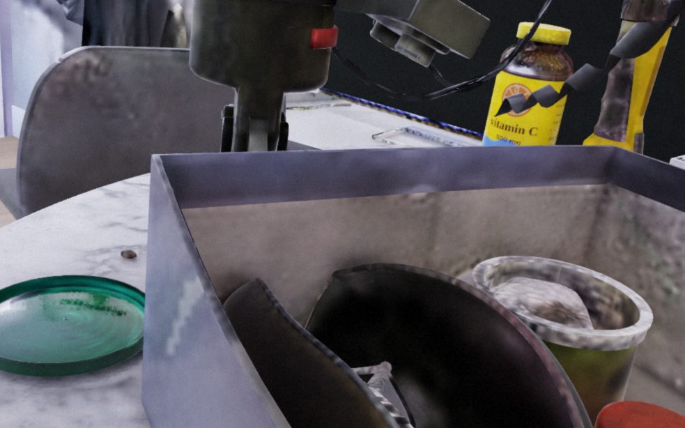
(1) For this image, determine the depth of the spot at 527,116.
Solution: ~28.2 inches.
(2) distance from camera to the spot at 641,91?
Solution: ~25.9 inches.
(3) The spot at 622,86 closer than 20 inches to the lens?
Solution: No.
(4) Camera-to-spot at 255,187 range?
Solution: ~11.3 inches.
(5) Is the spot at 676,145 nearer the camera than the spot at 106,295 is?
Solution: No.
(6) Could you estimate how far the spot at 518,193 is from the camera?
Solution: ~14.5 inches.
